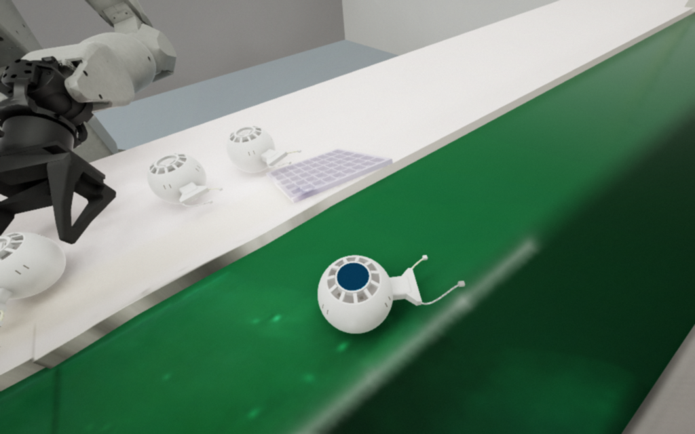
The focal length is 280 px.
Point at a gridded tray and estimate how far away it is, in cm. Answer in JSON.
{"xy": [303, 175], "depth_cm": 37.6}
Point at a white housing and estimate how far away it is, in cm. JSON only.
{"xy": [355, 305], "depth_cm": 20.9}
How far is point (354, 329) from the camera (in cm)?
21.8
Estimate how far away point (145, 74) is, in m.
0.55
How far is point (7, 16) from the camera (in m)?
0.55
